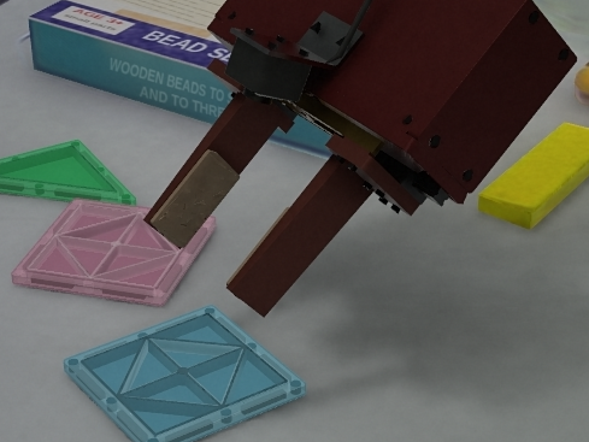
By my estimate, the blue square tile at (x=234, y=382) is 27.0 inches from the camera.
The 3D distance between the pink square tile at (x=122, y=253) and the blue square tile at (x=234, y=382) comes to 4.7 inches.
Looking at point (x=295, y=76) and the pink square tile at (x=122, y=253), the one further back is the pink square tile at (x=122, y=253).
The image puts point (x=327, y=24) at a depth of 26.4 inches.
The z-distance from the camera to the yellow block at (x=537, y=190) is 32.1 inches.
